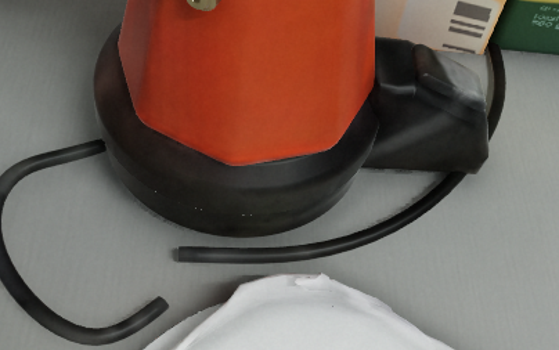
Tell me how far into the scene the spot at [169, 249] sits, measured from the camera. In cm, please. Answer in a sentence.

I'd estimate 30.8 centimeters.

For this image, determine the depth of the spot at [490, 342]. In cm, please. Answer in a sentence.

It's roughly 29.7 centimeters from the lens.

Where along the depth axis is the spot at [212, 345], counting from the camera? In cm, please. Answer in a sentence.

Its depth is about 27.3 centimeters.

